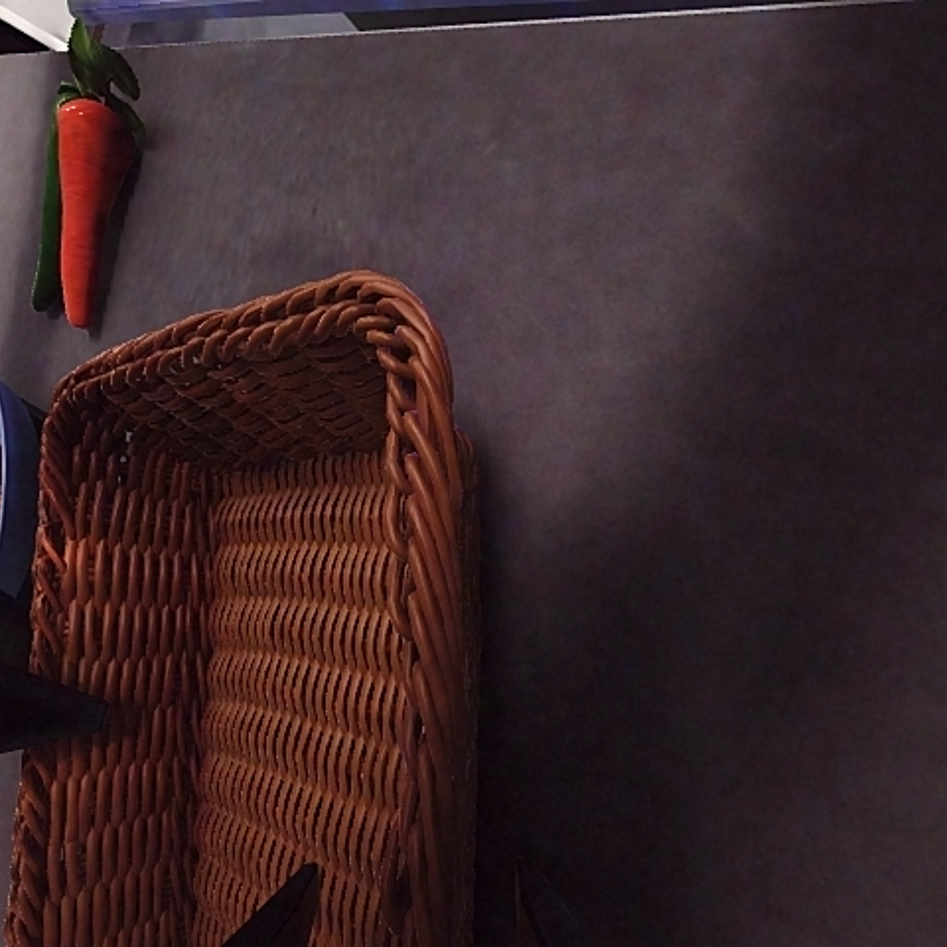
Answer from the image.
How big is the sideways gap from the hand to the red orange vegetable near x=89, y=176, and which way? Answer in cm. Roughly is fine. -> Left: 23 cm
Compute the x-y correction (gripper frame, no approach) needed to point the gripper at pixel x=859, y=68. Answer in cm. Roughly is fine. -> Right: 10 cm / up: 19 cm
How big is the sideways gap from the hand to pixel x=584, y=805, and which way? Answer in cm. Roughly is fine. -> Right: 4 cm
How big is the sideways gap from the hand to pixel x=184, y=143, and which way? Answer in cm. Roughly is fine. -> Left: 16 cm
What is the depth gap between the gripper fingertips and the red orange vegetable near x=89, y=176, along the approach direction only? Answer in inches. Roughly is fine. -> 9 in
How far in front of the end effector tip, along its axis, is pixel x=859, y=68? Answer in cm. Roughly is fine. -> 3 cm
